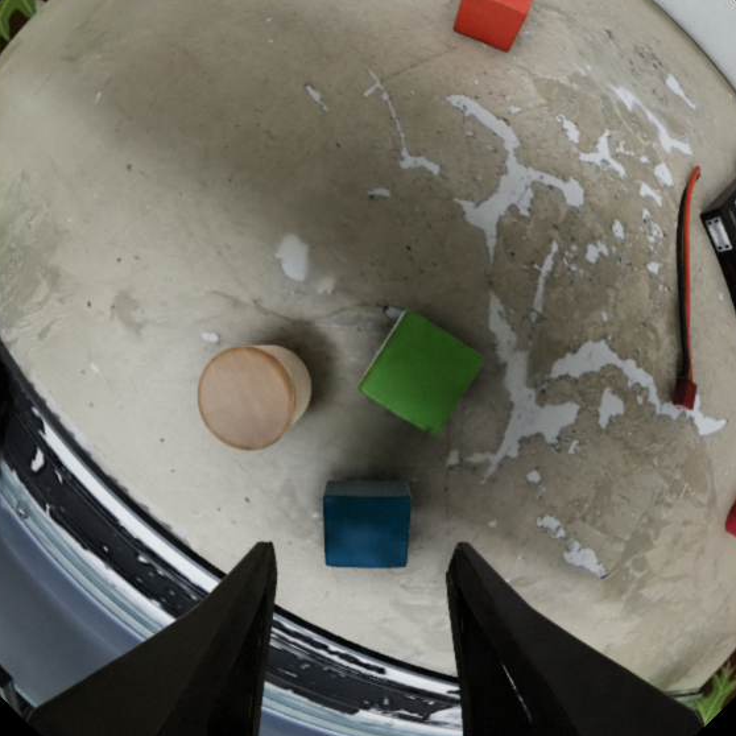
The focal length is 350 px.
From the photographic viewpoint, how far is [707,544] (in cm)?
13.1

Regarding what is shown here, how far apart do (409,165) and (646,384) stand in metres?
0.139

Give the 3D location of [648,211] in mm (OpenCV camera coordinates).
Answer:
(134, -72, 116)

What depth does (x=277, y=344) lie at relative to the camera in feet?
0.392

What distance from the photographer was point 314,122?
11.3 centimetres

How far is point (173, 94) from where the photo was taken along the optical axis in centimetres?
11.0

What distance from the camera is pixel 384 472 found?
4.85 inches

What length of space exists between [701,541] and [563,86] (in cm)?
27.7

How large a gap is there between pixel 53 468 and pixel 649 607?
353mm

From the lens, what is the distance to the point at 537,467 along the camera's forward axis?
124 mm

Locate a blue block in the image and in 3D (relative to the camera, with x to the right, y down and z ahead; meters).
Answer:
[350, 516], at (-0.006, 0.049, 0.109)

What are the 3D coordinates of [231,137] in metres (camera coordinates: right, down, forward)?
(-0.056, -0.093, 0.113)

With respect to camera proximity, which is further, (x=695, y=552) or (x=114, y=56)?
(x=695, y=552)

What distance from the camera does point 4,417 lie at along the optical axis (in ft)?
0.392

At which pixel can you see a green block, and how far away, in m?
[417, 364], 0.105 m

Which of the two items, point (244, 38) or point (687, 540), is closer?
point (244, 38)

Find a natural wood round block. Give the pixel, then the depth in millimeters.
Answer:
(261, 388), 90 millimeters

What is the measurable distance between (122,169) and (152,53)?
0.080 meters

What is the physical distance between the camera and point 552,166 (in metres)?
0.115
